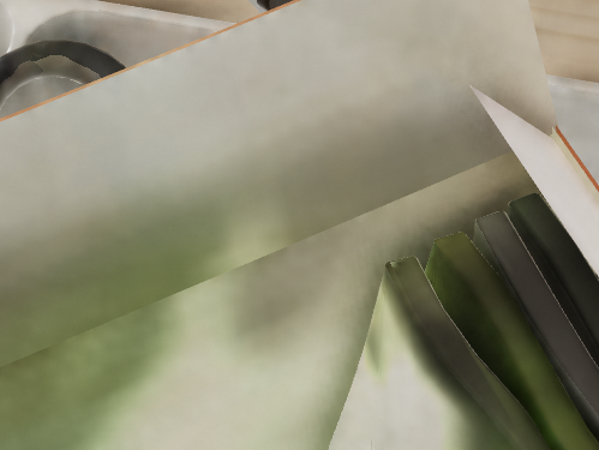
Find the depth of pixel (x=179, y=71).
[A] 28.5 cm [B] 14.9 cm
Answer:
A
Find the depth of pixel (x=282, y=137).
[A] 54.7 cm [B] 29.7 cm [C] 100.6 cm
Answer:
B
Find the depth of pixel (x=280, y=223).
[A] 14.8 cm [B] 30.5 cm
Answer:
B
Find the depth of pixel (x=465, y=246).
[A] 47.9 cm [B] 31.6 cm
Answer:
B
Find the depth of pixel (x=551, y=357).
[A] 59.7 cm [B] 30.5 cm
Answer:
B
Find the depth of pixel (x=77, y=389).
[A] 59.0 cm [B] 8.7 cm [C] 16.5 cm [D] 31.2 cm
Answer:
D
